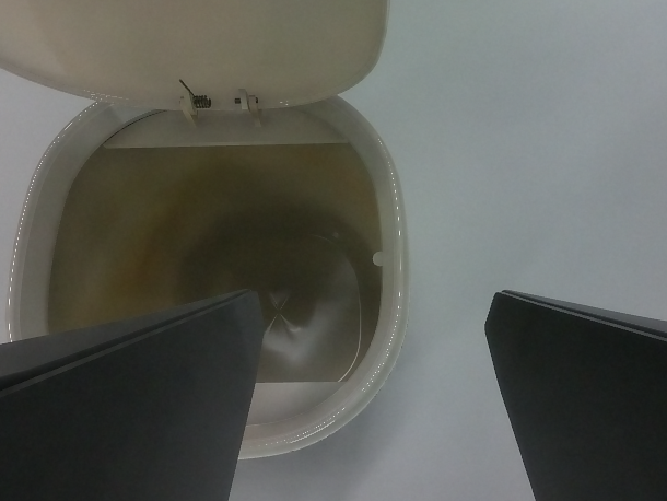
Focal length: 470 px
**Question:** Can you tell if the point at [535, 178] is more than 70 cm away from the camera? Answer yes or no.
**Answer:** no

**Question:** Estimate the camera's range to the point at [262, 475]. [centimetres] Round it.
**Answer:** 26

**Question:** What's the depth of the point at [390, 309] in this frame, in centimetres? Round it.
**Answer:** 15

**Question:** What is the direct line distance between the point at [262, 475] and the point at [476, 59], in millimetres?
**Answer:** 305

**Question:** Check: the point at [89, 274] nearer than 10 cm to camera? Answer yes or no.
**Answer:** no

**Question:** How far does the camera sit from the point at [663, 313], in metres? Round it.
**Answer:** 0.27

